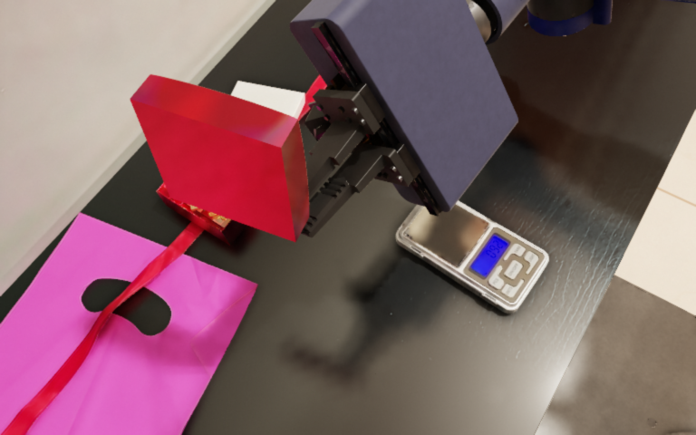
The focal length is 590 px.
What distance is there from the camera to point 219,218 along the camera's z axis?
1.756 feet

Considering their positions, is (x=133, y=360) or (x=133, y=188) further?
(x=133, y=188)

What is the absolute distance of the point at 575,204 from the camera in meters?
0.521

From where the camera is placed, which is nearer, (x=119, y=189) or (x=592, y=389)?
(x=119, y=189)

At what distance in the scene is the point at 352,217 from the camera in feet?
1.742

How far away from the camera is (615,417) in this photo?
829mm

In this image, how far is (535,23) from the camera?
0.476m

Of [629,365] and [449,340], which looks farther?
[629,365]

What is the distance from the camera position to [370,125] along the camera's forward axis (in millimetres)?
325

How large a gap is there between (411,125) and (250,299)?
0.235 m

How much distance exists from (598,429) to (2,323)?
0.747 m

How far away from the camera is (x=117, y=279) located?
520 millimetres

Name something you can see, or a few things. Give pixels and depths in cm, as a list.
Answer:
- red box lid (198,122): 26.7 cm
- pink bag (138,375): 47.8 cm
- silver digital scale (505,278): 47.7 cm

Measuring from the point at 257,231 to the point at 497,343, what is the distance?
8.92 inches

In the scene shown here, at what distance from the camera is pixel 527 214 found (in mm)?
520

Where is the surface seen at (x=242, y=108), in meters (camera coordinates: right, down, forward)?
(-0.048, -0.049, 0.267)

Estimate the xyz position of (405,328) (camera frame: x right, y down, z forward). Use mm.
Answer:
(47, 90, 481)

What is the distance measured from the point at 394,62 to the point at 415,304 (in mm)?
232
